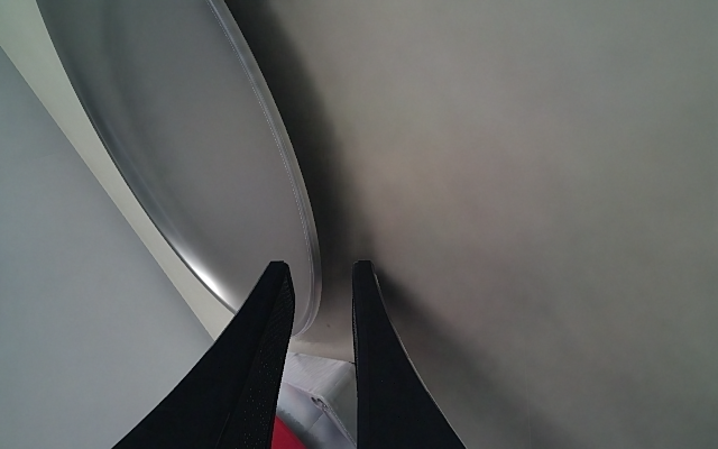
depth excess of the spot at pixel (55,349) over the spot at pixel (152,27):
214 mm.
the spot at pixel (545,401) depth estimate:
85 mm.
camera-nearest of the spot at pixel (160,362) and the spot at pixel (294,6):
The spot at pixel (294,6).
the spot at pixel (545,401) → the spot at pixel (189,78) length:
159 mm.
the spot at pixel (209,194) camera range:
170 mm.
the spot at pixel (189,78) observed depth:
123 mm.
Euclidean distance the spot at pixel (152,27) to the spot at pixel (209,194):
76 mm.
